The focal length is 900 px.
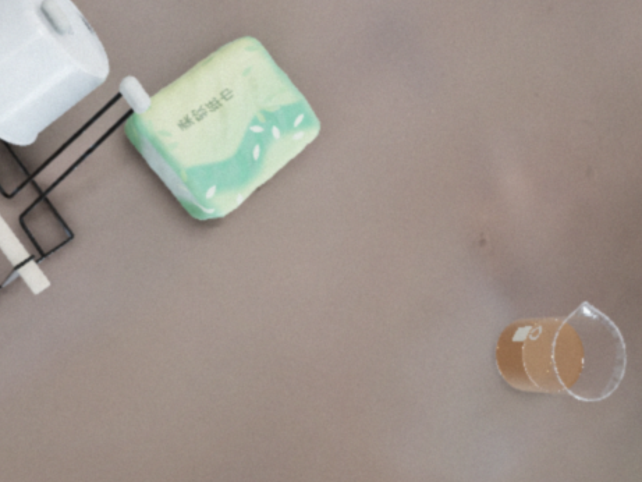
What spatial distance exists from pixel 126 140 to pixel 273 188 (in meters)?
0.14

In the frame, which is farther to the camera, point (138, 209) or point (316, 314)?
point (316, 314)

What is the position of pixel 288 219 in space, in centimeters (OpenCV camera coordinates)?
(-2.8, -1.9, 79.2)

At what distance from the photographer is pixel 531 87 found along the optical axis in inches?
35.72

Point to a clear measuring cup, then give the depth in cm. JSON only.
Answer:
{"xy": [539, 357], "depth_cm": 78.7}

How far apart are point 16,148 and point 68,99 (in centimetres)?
15.4

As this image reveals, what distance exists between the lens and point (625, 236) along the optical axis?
0.93m

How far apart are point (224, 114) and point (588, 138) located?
16.12 inches

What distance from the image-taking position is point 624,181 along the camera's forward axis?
3.080 feet

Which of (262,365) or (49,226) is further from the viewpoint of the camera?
(262,365)

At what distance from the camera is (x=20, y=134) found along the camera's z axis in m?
0.58

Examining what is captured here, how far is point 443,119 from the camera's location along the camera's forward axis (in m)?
0.86

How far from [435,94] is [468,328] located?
0.23 metres

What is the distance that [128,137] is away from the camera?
0.73 metres

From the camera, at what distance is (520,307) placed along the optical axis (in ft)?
2.87

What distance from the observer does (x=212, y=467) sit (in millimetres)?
743

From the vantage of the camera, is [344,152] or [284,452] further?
[344,152]

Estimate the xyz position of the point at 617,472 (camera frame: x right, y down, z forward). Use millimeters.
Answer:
(293, 229, 895)
